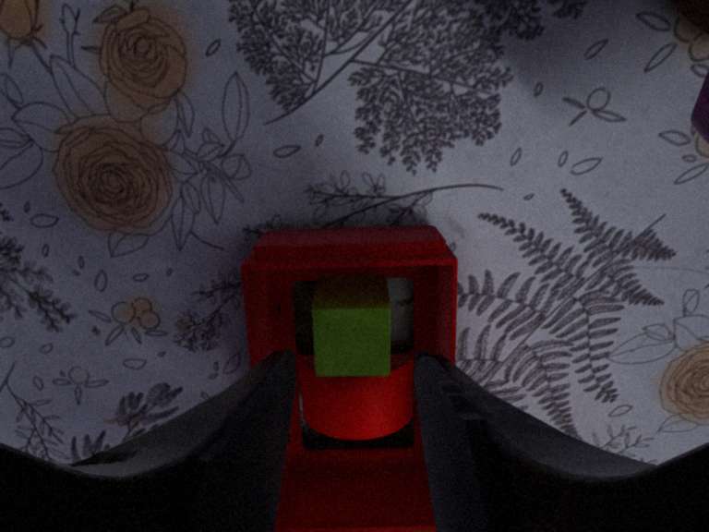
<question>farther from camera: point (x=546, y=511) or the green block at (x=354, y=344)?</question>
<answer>The green block at (x=354, y=344) sits farther back.</answer>
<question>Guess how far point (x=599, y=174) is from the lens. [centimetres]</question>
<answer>It's about 16.6 centimetres away.</answer>
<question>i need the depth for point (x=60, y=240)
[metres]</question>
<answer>I'd estimate 0.177 metres.</answer>
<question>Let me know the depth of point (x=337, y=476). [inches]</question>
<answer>It's roughly 7.7 inches from the lens.</answer>
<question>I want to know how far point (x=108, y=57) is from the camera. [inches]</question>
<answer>Its depth is about 6.0 inches.</answer>
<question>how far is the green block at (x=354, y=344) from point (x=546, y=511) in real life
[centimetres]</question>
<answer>Somewhere around 10.2 centimetres.</answer>
